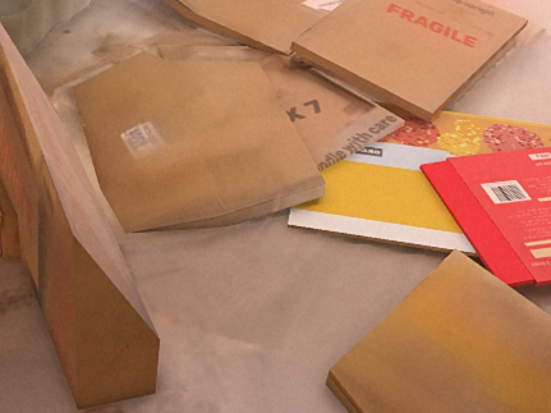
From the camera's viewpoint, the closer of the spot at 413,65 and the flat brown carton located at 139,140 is the flat brown carton located at 139,140.
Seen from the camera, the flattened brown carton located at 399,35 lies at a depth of 130.1 cm.
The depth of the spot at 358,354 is 81.7 cm.
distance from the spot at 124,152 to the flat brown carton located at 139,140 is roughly 2.9 cm
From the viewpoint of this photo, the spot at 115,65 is 115.5 cm away.
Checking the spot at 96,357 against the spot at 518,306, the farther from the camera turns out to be the spot at 518,306.
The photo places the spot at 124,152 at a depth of 102.7 cm.
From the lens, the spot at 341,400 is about 80.1 cm away.
